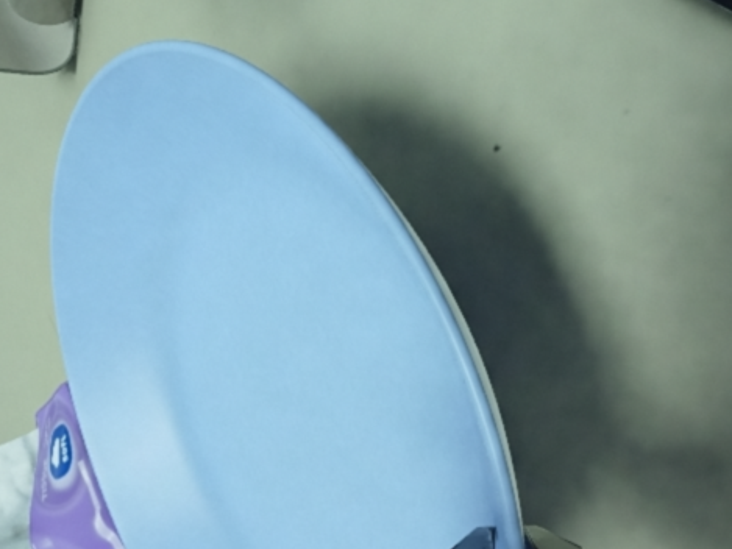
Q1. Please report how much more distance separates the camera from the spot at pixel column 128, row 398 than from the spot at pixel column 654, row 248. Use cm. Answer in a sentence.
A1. Depth difference is 9.5cm.

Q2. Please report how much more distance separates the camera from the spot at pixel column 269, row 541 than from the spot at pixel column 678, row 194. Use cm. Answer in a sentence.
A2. Depth difference is 7.2cm.

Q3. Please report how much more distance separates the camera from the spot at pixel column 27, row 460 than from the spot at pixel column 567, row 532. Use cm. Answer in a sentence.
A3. Depth difference is 14.0cm.

